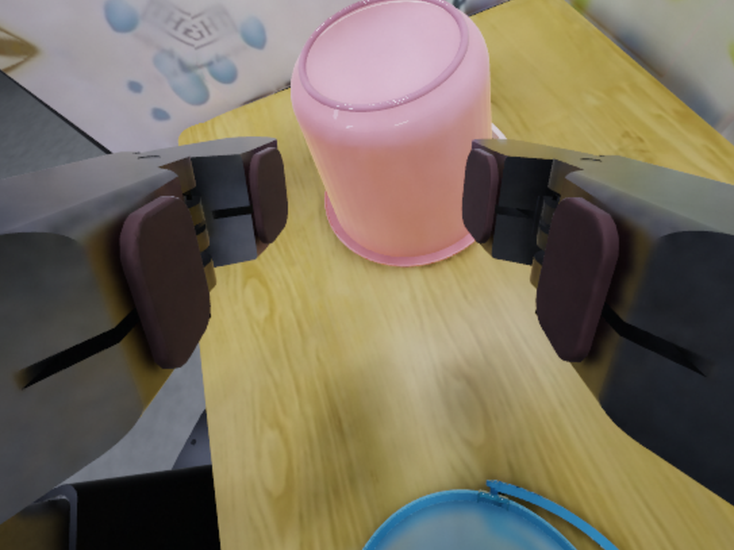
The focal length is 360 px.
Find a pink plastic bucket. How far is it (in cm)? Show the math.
Position in the image: (408, 61)
Endpoints: (313, 158), (490, 102)
Size in the image = √((490 − 313)² + (158 − 102)²) = 186 px
Real size ≈ 14.8 cm
Depth = focal length × real size / size in the image = 360 × 14.8 / 186 = 28.6 cm
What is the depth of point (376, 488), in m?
0.302
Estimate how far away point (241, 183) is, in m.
0.105
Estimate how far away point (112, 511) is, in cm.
32.1
